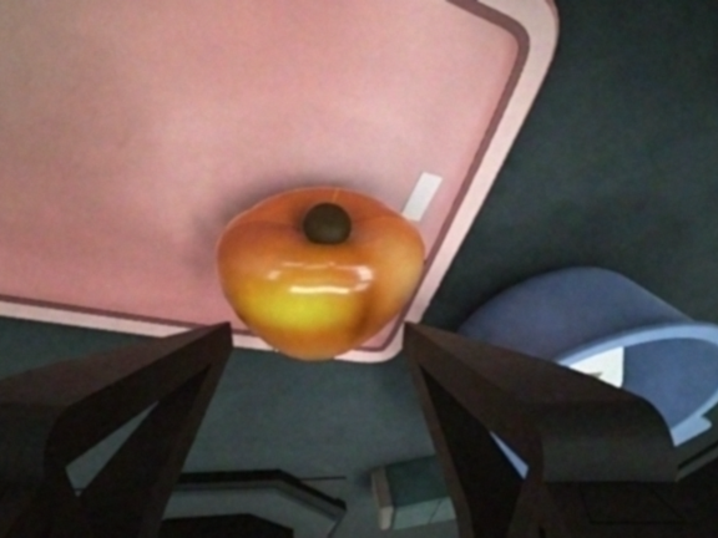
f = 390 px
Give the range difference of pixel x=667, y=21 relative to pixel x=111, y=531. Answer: ~0.042 meters.
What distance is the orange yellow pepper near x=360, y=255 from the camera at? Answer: ~0.092 meters.
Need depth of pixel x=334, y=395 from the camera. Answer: ~0.211 meters.
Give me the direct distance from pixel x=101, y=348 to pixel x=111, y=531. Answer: ~0.101 meters.
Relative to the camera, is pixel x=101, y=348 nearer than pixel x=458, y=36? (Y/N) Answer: N.
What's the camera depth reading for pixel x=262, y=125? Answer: ~0.106 meters.
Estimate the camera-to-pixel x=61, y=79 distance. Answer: ~0.090 meters.
